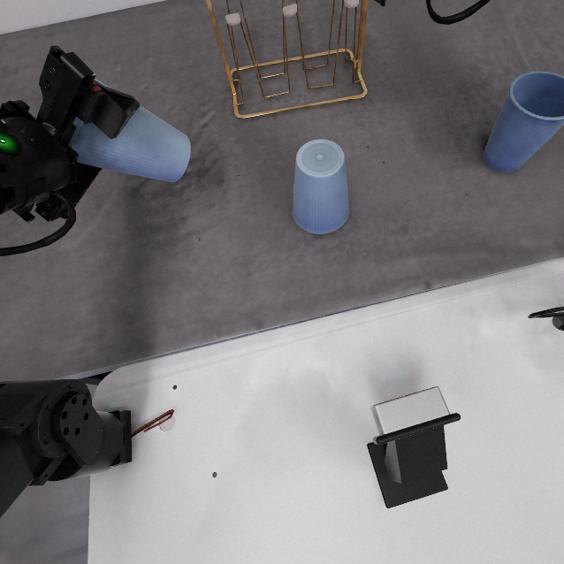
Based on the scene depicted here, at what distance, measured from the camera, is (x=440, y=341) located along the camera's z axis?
0.39m

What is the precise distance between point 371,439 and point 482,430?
11.9 cm

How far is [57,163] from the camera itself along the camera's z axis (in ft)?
0.88

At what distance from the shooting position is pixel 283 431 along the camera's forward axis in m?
0.38

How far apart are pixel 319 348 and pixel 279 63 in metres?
0.54

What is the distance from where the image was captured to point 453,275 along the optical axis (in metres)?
0.43

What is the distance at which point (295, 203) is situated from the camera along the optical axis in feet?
1.49

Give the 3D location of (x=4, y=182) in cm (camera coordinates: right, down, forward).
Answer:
(-18.4, -6.7, 23.4)

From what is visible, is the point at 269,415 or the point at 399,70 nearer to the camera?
the point at 269,415

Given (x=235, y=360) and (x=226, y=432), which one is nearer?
(x=226, y=432)

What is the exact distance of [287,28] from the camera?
0.66 m

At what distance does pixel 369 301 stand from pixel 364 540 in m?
0.25

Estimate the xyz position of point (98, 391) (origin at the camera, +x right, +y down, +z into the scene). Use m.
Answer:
(-0.222, 0.133, 0.426)

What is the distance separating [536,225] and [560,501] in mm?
329

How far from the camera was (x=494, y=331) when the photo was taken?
1.278 feet

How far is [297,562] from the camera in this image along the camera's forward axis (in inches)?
13.00

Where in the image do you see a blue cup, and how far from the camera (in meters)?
(326, 199), 0.414 meters

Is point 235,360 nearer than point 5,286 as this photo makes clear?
Yes
